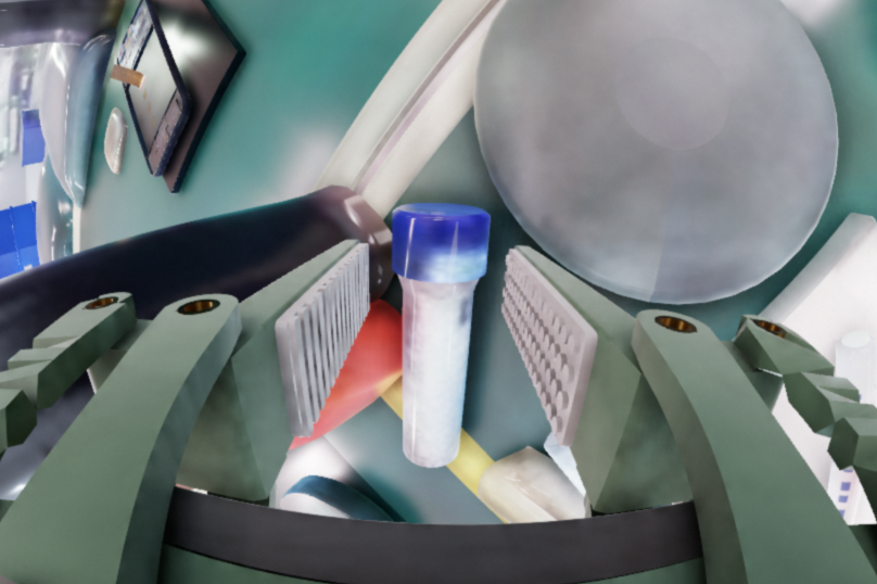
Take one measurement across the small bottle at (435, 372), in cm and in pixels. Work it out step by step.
Physical size: about 2.5 cm
Endpoints: (402, 370), (466, 374)
Apparent size = sqrt((466 - 402)^2 + (374 - 370)^2) = 64 px
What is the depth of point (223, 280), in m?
0.112
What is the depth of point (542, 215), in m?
0.115
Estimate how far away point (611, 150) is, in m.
0.093
